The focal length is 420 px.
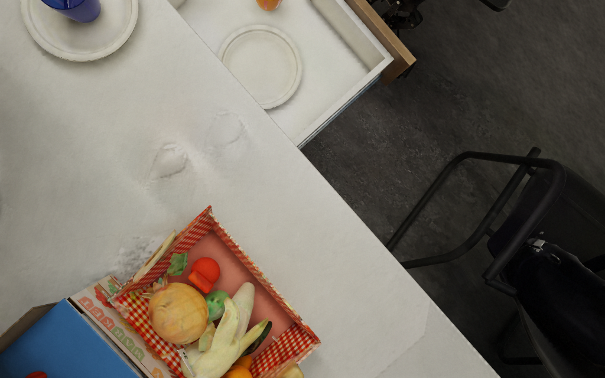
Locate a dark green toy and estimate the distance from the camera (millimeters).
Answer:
[256, 345], 630 millimeters

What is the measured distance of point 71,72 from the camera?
0.69 m

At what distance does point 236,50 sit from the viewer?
0.87 metres

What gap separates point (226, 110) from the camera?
0.71 metres

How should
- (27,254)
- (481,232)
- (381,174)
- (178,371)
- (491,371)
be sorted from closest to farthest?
(178,371) < (27,254) < (491,371) < (481,232) < (381,174)

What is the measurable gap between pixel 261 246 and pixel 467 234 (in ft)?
3.97

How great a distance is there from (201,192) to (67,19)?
352 mm

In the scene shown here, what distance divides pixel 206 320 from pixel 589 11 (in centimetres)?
200.0

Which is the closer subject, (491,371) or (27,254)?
(27,254)

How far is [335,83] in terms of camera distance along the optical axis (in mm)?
896

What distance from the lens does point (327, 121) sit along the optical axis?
2.917 feet

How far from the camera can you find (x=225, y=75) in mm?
712

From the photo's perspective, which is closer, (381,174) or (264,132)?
(264,132)

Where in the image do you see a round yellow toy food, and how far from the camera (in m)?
(181, 304), 0.579 m

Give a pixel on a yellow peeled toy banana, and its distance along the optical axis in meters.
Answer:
[207,357], 0.594 meters

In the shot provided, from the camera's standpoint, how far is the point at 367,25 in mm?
804

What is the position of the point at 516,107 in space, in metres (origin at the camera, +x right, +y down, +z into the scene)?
(0.875, -0.333, 1.704)

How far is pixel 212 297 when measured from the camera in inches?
25.41

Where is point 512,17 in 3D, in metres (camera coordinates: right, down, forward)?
(0.863, -0.705, 1.710)

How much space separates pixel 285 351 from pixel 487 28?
5.204ft
